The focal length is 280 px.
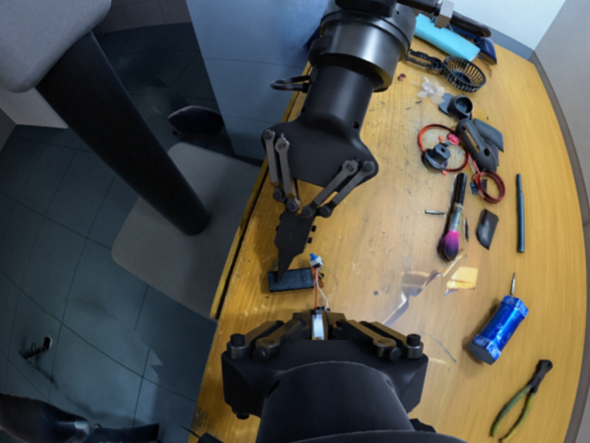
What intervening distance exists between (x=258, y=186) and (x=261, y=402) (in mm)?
261

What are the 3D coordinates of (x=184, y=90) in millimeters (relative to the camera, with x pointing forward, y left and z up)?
(1556, 718, 836)

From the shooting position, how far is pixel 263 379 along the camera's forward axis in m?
0.092

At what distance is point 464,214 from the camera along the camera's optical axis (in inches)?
10.99

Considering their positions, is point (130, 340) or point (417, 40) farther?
point (130, 340)

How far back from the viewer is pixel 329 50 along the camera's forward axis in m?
0.168

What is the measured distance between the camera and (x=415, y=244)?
0.268 metres

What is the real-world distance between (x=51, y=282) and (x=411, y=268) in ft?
5.788

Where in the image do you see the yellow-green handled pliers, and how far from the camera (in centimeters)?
(545, 365), 19.5 centimeters

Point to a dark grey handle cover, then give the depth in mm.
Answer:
(491,164), 289 mm

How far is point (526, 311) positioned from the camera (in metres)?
0.204

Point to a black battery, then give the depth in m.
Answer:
(296,280), 0.236 m

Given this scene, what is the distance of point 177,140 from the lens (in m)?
1.407

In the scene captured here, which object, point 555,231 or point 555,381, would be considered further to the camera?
point 555,231

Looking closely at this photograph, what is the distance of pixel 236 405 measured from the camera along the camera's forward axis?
0.098 metres

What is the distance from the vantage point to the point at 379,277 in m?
0.258

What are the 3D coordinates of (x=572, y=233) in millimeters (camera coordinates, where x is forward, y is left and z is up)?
(264, -412, -16)

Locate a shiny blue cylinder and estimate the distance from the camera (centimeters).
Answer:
(499, 323), 20.7 centimeters

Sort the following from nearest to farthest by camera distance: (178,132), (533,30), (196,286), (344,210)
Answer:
(344,210), (533,30), (196,286), (178,132)

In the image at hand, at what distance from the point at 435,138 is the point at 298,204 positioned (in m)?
0.231

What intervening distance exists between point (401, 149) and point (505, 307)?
0.713 feet
